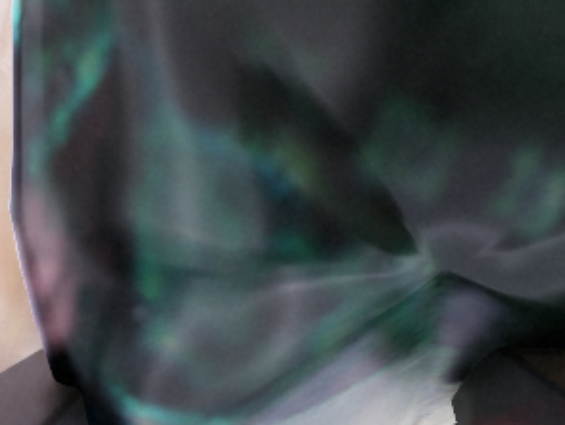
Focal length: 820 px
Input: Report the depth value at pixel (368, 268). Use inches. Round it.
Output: 3
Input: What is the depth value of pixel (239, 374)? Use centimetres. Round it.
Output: 7
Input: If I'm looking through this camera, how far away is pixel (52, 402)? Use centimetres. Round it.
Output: 7
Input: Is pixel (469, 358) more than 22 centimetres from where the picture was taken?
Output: No
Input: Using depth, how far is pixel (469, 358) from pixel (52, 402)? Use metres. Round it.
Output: 0.05
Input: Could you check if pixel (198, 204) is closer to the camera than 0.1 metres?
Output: Yes
